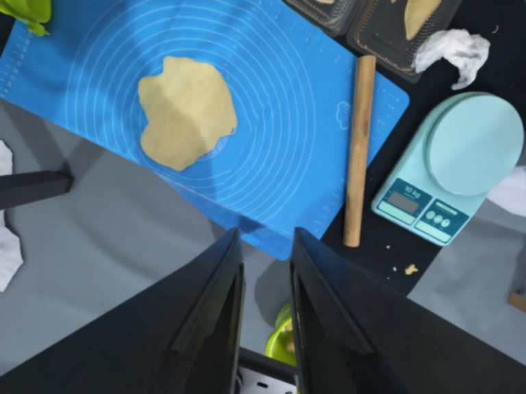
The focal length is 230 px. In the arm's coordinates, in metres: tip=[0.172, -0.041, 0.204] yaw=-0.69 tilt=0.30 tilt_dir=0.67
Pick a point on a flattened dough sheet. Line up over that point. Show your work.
Flattened dough sheet: at (199, 112)
Where the gripper would land: (252, 171)
Gap right in the picture ~ -0.074 m
Gap up in the picture ~ 0.085 m
Picture right, in the arm's axes = (cos(yaw), sin(yaw)) = (cos(-0.69), sin(-0.69)) = (0.771, -0.637)
Picture up, in the arm's axes = (-sin(yaw), cos(yaw)) = (0.637, 0.771)
Move = gap right * picture right + gap up * picture up = -0.074 * (0.771, -0.637) + 0.085 * (0.637, 0.771) = (-0.003, 0.113) m
Target = tip + move = (0.172, -0.041) + (-0.003, 0.113) = (0.169, 0.072) m
Distance to move = sqrt((-0.003)**2 + 0.113**2) = 0.113 m
Lined up to begin with (within 0.02 m)? 0.113 >= 0.02, so no
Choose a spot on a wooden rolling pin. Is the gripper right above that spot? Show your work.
Wooden rolling pin: at (352, 229)
Where the gripper would land: (252, 171)
Gap right in the picture ~ 0.156 m
Gap up in the picture ~ -0.088 m
Picture right, in the arm's axes = (cos(yaw), sin(yaw)) = (cos(-0.69), sin(-0.69)) = (0.771, -0.637)
Picture up, in the arm's axes = (-sin(yaw), cos(yaw)) = (0.637, 0.771)
Move = gap right * picture right + gap up * picture up = 0.156 * (0.771, -0.637) + (-0.088) * (0.637, 0.771) = (0.064, -0.167) m
Target = tip + move = (0.172, -0.041) + (0.064, -0.167) = (0.236, -0.208) m
Distance to move = sqrt(0.064**2 + (-0.167)**2) = 0.179 m
Lined up (within 0.02 m)? 0.179 >= 0.02, so no
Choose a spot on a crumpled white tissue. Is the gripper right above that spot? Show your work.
Crumpled white tissue: at (459, 51)
Where the gripper would land: (252, 171)
Gap right in the picture ~ 0.292 m
Gap up in the picture ~ 0.169 m
Picture right, in the arm's axes = (cos(yaw), sin(yaw)) = (cos(-0.69), sin(-0.69)) = (0.771, -0.637)
Picture up, in the arm's axes = (-sin(yaw), cos(yaw)) = (0.637, 0.771)
Move = gap right * picture right + gap up * picture up = 0.292 * (0.771, -0.637) + 0.169 * (0.637, 0.771) = (0.333, -0.056) m
Target = tip + move = (0.172, -0.041) + (0.333, -0.056) = (0.505, -0.097) m
Distance to move = sqrt(0.333**2 + (-0.056)**2) = 0.338 m
Lined up (within 0.02 m)? 0.338 >= 0.02, so no
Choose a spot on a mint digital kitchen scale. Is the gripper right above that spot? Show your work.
Mint digital kitchen scale: at (418, 186)
Where the gripper would land: (252, 171)
Gap right in the picture ~ 0.255 m
Gap up in the picture ~ -0.022 m
Picture right, in the arm's axes = (cos(yaw), sin(yaw)) = (cos(-0.69), sin(-0.69)) = (0.771, -0.637)
Picture up, in the arm's axes = (-sin(yaw), cos(yaw)) = (0.637, 0.771)
Move = gap right * picture right + gap up * picture up = 0.255 * (0.771, -0.637) + (-0.022) * (0.637, 0.771) = (0.183, -0.179) m
Target = tip + move = (0.172, -0.041) + (0.183, -0.179) = (0.355, -0.220) m
Distance to move = sqrt(0.183**2 + (-0.179)**2) = 0.256 m
Lined up (within 0.02 m)? 0.256 >= 0.02, so no
